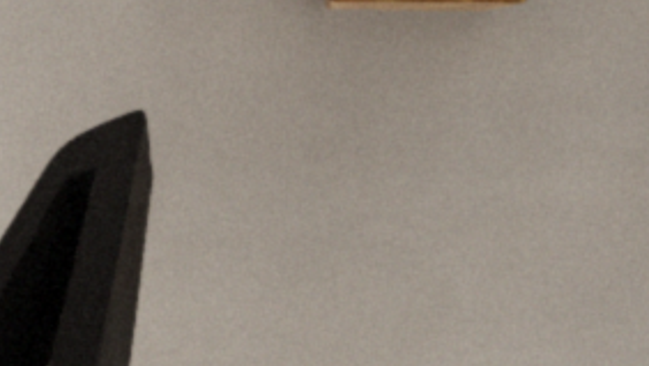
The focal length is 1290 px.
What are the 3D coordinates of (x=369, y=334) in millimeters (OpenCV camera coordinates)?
(9, 31, 267)

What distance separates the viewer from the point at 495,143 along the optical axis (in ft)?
0.716

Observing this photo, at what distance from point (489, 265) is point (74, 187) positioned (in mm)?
143

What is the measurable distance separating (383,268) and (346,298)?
0.013 m

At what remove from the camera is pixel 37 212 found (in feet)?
0.356

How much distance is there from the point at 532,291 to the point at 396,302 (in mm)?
27

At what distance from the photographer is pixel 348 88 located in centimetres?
20.8

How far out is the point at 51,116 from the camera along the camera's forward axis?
214 millimetres

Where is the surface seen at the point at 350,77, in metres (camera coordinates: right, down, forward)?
(0.004, -0.017, 0.206)

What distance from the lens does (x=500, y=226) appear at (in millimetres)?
237

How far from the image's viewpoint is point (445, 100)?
210mm

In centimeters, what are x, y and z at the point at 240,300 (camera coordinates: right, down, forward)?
(-1.7, 2.3, 25.7)

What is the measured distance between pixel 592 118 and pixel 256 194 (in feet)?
0.197

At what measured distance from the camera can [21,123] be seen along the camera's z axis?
215 mm

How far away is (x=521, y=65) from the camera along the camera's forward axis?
0.667ft

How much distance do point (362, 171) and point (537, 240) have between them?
3.8cm

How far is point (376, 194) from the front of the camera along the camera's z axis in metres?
0.230
